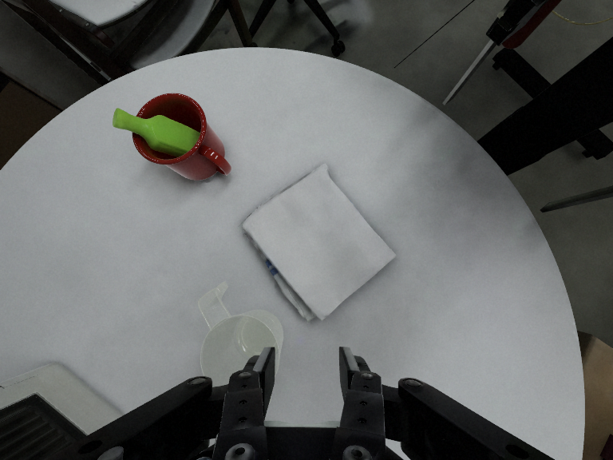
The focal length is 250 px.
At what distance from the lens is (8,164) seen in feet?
1.30

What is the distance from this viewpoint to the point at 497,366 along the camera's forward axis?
314 millimetres

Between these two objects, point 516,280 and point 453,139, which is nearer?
point 516,280

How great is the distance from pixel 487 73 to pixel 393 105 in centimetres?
119.8

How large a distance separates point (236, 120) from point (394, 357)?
15.97 inches

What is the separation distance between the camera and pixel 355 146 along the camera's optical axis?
0.37 m

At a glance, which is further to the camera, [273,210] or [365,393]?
[273,210]

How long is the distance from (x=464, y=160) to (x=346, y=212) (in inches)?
7.46

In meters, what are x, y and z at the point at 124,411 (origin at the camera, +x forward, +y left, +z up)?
(0.332, 0.244, -0.243)

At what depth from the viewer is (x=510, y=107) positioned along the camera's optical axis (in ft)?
3.72

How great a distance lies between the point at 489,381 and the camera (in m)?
0.31

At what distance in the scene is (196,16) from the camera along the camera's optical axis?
0.82 meters

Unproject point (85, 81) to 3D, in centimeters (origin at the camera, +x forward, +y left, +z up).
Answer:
(108.8, 97.3, 65.0)

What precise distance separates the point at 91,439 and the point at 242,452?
0.05 metres

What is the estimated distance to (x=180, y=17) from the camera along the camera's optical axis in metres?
0.83

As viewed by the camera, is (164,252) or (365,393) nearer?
(365,393)

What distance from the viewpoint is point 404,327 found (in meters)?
0.33
